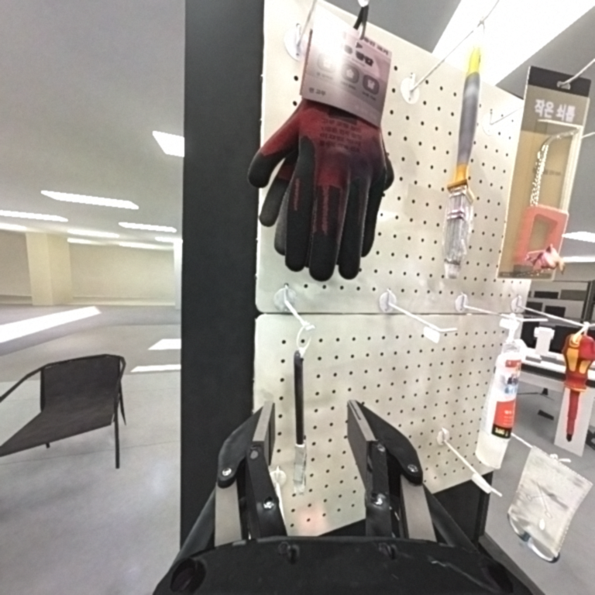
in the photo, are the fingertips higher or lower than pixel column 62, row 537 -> Higher
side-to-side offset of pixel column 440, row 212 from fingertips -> Right by 236 mm
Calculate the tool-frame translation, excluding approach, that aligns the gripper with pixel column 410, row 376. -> Right by 200 mm, then down by 61 mm
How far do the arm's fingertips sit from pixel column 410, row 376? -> Approximately 293 mm
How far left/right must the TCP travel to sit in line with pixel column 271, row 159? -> Left by 31 mm
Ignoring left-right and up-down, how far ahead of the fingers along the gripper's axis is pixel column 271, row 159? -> Approximately 21 mm
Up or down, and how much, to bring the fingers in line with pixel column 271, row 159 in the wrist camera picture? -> Up by 202 mm
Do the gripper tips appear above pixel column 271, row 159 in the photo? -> No
